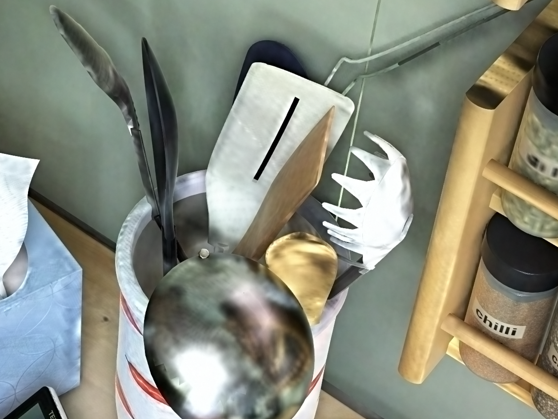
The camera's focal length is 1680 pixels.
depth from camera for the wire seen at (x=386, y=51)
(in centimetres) 93.6
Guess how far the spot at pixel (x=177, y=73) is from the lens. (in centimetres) 107.3
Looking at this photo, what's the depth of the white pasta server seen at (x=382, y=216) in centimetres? 89.5
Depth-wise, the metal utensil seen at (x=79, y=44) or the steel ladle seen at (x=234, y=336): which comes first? steel ladle
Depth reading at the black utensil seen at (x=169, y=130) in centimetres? 96.7
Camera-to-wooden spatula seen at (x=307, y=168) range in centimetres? 92.5
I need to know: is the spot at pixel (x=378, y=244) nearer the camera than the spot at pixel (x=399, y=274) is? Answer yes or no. Yes
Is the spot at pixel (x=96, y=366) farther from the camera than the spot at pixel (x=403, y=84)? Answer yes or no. Yes
